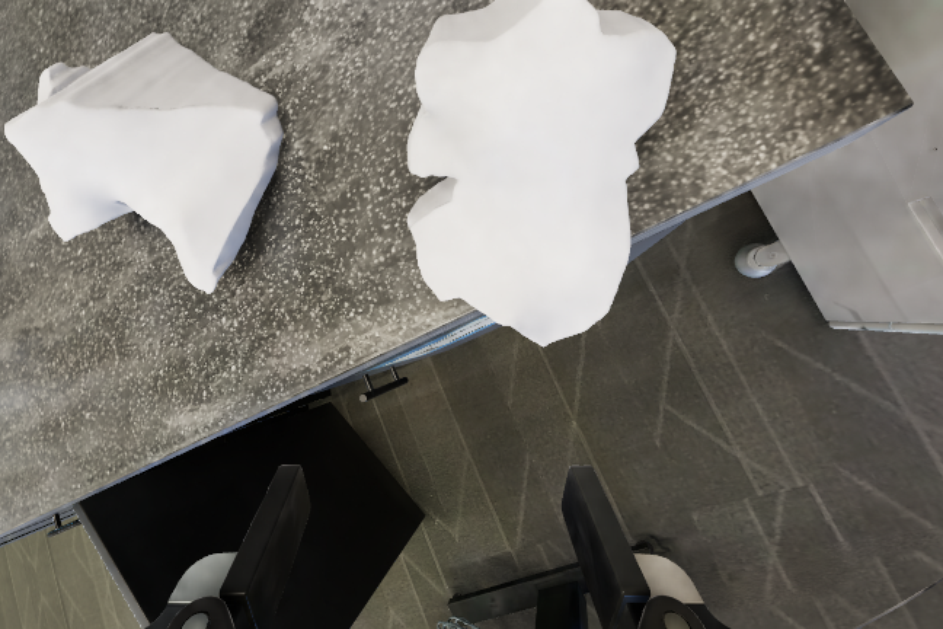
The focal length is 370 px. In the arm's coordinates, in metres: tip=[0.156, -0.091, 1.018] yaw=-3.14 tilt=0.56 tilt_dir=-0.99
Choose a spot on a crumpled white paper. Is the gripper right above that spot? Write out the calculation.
Crumpled white paper: at (539, 137)
Spot straight below the gripper: (545, 331)
Error right in the picture ≈ 0.036 m
Error up in the picture ≈ 0.103 m
Picture right, in the arm's axes = (cos(yaw), sin(yaw)) = (cos(-3.14), sin(-3.14)) = (-1.000, -0.002)
Picture up, in the arm's axes = (-sin(yaw), cos(yaw)) = (0.002, -1.000)
Move = error right * picture right + error up * picture up = 0.036 * (-1.000, -0.002) + 0.103 * (0.002, -1.000) = (-0.036, -0.103) m
Goal = tip + move = (0.156, -0.091) + (-0.036, -0.103) = (0.120, -0.194) m
Distance to move = sqrt((-0.036)^2 + (-0.103)^2) = 0.109 m
Lined up (within 0.02 m)? 0.109 >= 0.02, so no
